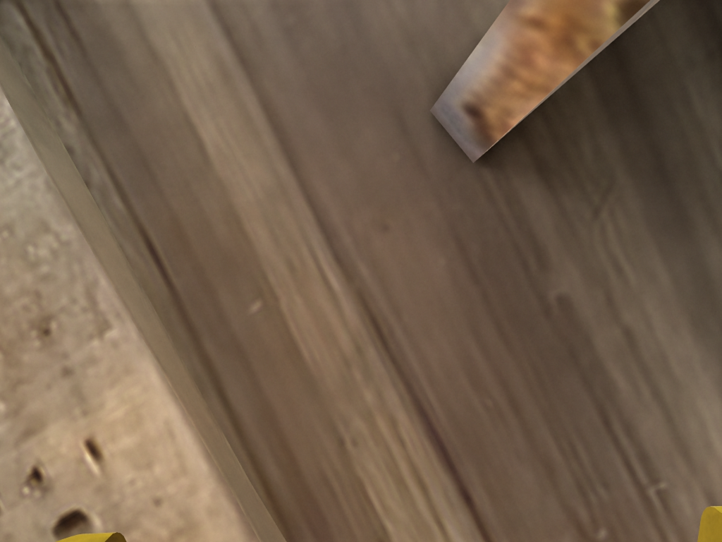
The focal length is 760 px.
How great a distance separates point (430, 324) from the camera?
0.224 m

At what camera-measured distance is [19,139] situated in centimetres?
17.4

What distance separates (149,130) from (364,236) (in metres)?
0.070

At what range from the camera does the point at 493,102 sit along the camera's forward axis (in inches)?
7.57

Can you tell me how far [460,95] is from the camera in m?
0.202

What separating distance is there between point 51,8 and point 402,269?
0.128 metres

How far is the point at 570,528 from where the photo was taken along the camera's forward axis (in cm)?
22.6

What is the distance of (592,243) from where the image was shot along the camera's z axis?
0.726ft

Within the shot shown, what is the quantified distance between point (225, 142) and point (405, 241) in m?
0.060

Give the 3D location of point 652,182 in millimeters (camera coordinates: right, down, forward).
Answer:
(84, -25, 220)

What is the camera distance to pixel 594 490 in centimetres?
22.5

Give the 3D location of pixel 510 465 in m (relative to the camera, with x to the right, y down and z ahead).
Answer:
(0.044, 0.057, 0.225)

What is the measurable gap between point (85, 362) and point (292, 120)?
9.3 cm

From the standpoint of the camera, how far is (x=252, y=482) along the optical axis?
8.99 inches
